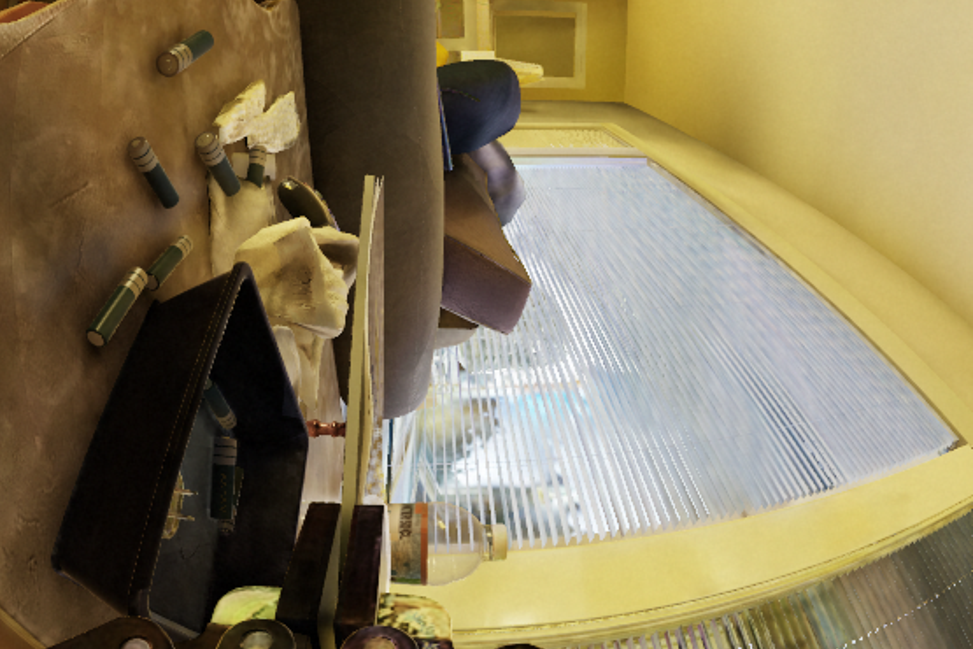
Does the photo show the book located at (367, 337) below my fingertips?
No.
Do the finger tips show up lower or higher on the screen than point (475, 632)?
Higher.
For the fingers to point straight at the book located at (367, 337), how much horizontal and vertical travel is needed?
Right by 0.1 inches; up by 1.4 inches.
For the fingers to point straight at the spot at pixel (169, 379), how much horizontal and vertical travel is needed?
Left by 3.3 inches; up by 0.1 inches.
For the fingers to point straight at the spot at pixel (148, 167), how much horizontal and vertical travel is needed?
Left by 4.3 inches; up by 3.4 inches.
